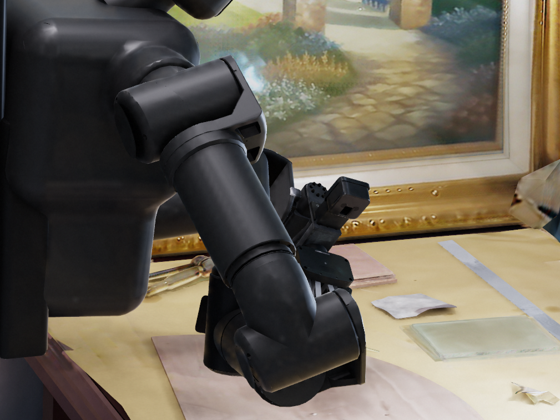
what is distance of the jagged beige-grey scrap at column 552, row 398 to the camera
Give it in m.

3.6 m

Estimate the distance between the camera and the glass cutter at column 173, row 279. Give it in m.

3.9 m

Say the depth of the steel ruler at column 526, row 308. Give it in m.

3.9 m

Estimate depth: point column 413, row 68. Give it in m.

4.1 m

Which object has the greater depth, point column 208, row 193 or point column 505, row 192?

point column 505, row 192

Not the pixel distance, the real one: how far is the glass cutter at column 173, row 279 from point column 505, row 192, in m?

0.6 m

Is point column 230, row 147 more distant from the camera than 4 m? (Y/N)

N

